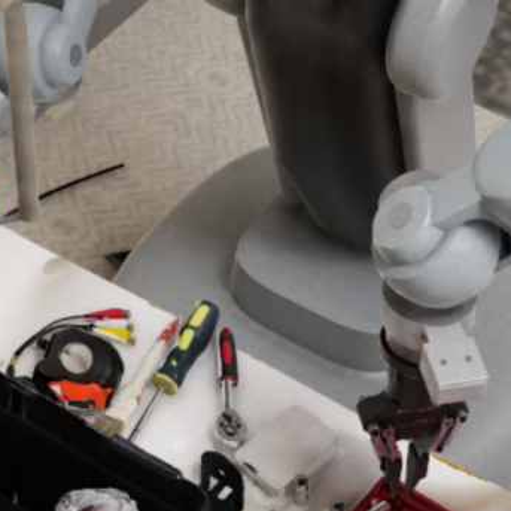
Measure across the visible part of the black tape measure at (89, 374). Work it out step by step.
True size: about 7.7 cm
Edge pixels: (43, 356), (119, 386)
Size in the image = sqrt((119 - 43)^2 + (386 - 356)^2) = 82 px
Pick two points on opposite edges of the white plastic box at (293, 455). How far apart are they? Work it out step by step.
True size: about 6.5 cm
Edge pixels: (264, 426), (312, 474)
Size in the image = sqrt((312 - 264)^2 + (474 - 426)^2) = 68 px
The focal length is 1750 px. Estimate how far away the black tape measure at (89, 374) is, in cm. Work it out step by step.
Depth = focal length * true size / size in the image = 1750 * 7.7 / 82 = 164.3 cm
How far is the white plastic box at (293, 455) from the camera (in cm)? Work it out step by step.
Depth = focal length * true size / size in the image = 1750 * 6.5 / 68 = 167.3 cm
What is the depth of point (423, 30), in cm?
157.3
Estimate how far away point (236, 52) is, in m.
2.787
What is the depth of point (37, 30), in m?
1.646
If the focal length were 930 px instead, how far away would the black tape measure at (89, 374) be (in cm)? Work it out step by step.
Depth = focal length * true size / size in the image = 930 * 7.7 / 82 = 87.3 cm
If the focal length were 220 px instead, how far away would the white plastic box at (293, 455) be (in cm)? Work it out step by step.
Depth = focal length * true size / size in the image = 220 * 6.5 / 68 = 21.0 cm
